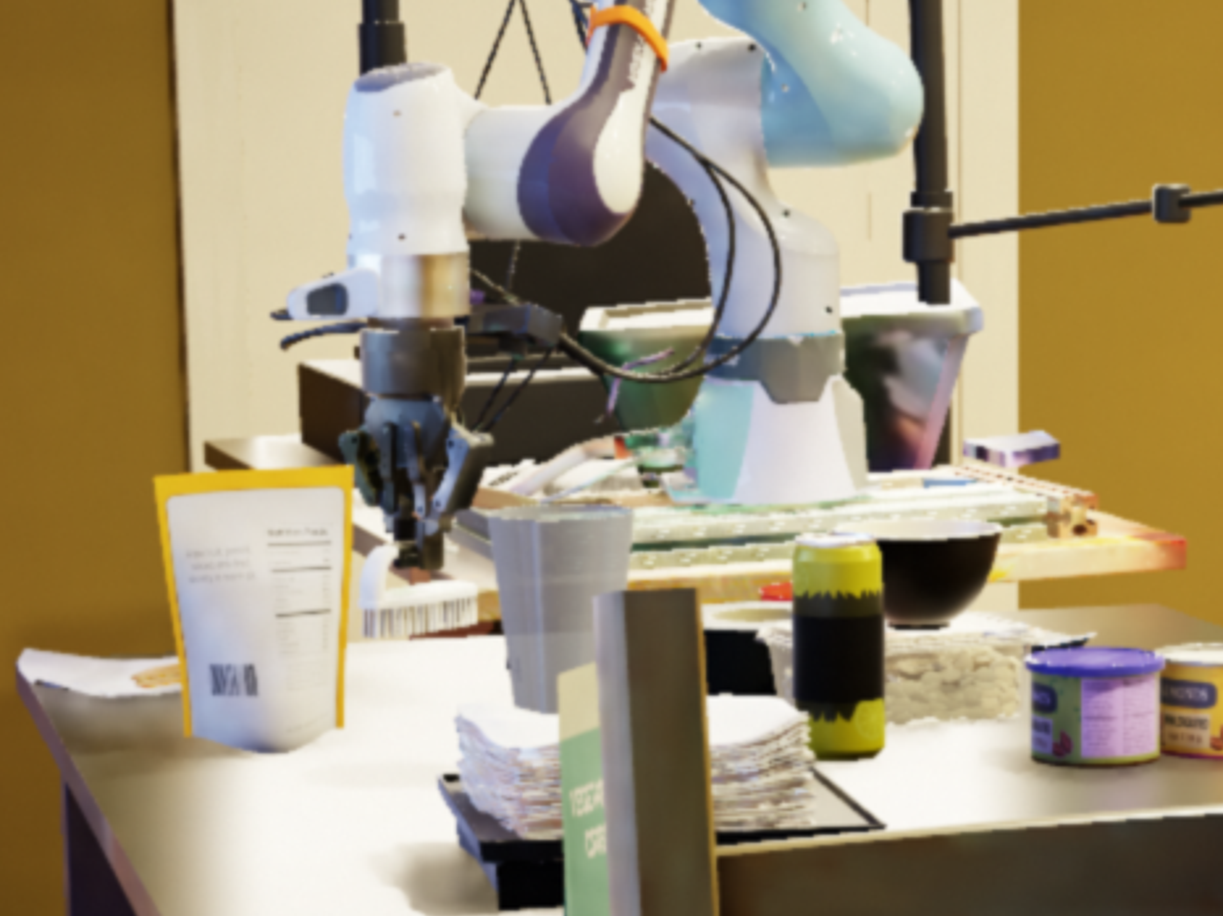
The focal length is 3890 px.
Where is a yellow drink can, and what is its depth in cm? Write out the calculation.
Location: (822, 597)
Opposite edges: (839, 533), (839, 761)
Apparent size = 761 - 533 = 228 px
True size ~ 14.9 cm
Depth = focal length * true size / apparent size = 3890 * 14.9 / 228 = 254.2 cm
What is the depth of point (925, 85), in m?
3.732
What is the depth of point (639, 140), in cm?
280.5
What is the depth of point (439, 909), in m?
2.113
